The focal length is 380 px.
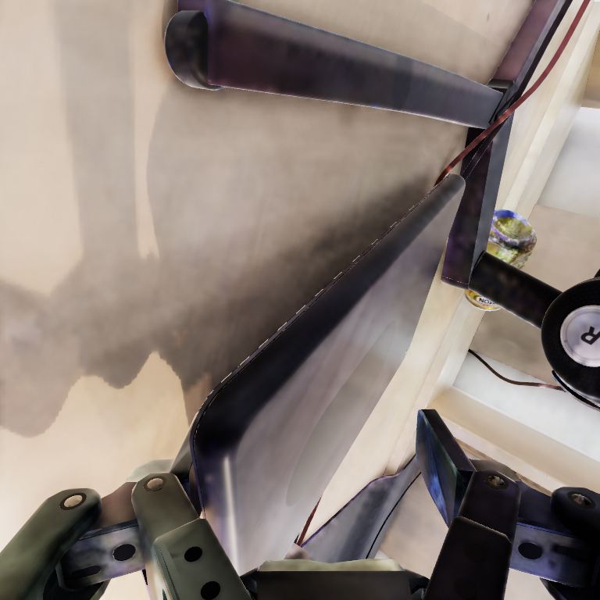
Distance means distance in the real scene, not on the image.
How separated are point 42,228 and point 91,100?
3.1cm

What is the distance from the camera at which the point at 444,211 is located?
0.23 metres

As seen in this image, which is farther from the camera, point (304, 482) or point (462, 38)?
point (462, 38)

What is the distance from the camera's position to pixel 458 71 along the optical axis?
0.24 m

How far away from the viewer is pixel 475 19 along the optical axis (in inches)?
8.92

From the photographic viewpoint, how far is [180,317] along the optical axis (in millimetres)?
131

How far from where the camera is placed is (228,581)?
0.230ft

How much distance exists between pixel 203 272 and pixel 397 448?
566 millimetres

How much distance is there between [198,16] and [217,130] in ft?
0.10

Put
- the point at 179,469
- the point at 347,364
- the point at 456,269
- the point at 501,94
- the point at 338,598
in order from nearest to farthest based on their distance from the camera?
the point at 338,598 < the point at 179,469 < the point at 347,364 < the point at 501,94 < the point at 456,269

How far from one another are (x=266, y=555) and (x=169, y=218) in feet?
0.52

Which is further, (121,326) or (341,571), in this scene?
(121,326)

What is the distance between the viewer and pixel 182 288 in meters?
0.13

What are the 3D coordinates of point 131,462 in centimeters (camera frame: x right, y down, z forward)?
(-6.2, 6.0, 13.9)

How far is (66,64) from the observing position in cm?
7.8

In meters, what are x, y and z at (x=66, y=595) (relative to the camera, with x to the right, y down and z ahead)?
(-0.058, 0.073, 0.094)

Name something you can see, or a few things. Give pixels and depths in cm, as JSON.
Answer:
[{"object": "black cable", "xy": [538, 384], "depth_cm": 55.9}]

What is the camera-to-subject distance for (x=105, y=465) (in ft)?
0.43
